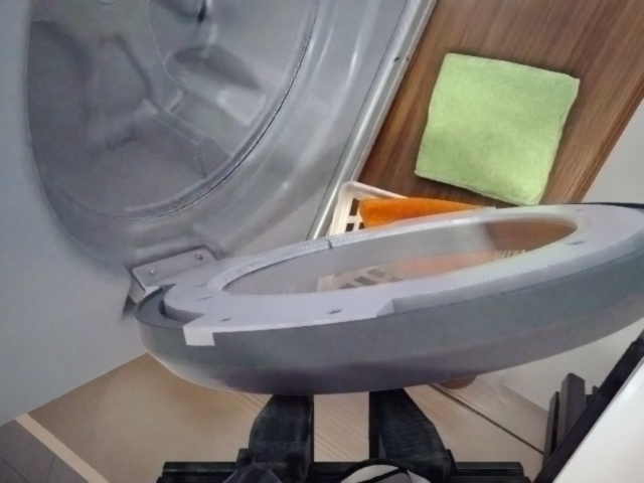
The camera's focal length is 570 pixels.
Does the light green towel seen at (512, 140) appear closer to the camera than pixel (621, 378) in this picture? No.
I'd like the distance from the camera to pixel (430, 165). The estimated depth of pixel (430, 165) from the camera is 47.3 centimetres.
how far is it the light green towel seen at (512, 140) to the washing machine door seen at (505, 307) The 3D distance between the light green towel seen at (512, 140) and the washing machine door seen at (505, 307) comes to 31.4 centimetres.
